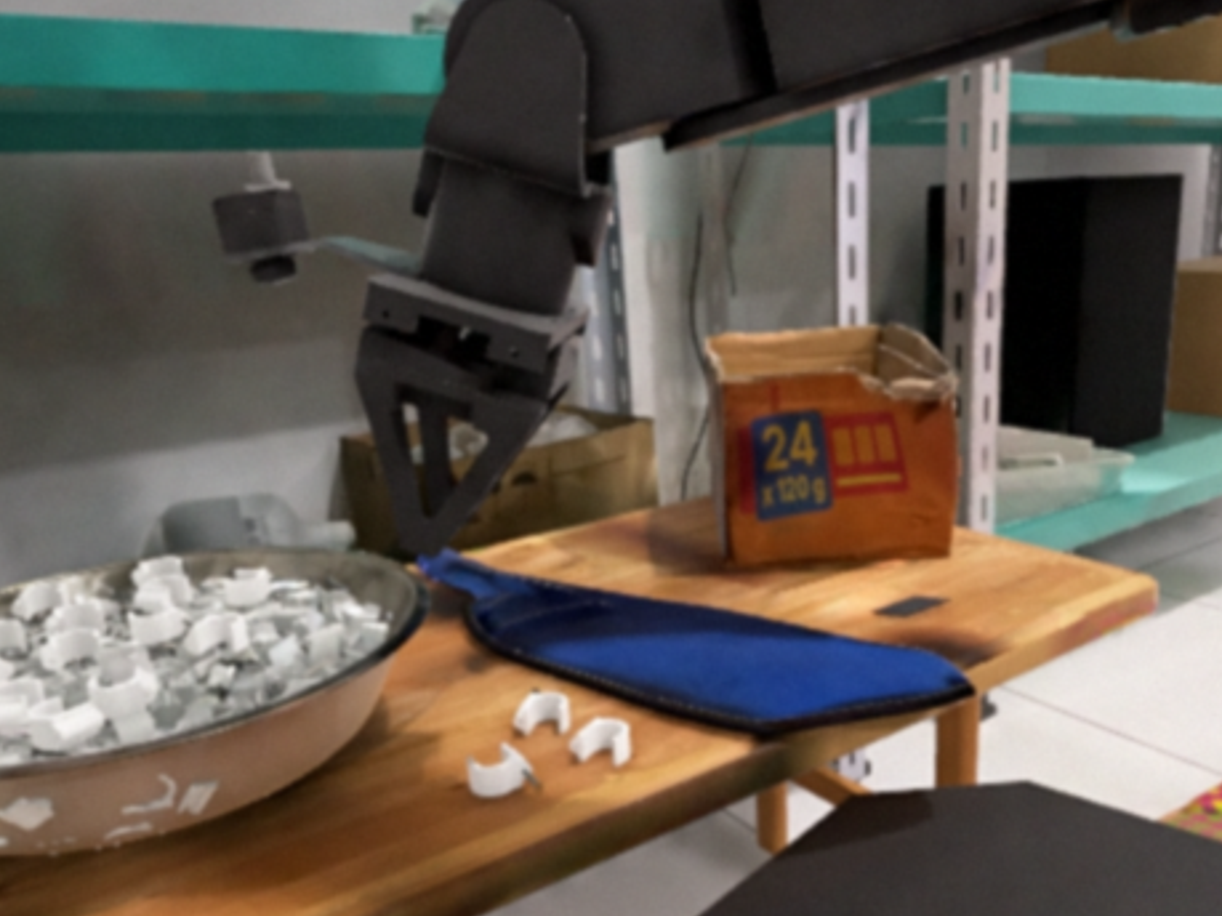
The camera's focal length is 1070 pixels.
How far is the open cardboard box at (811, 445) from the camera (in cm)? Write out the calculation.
Actual size ≈ 16.1 cm
Opposite edges: (708, 451), (957, 438)
Size in the image = √((957 - 708)² + (451 - 438)²) = 249 px
Depth = focal length × actual size / size in the image = 1070 × 16.1 / 249 = 69.2 cm
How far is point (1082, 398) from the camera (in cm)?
137.8
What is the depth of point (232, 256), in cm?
39.5
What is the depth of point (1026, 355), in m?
1.402
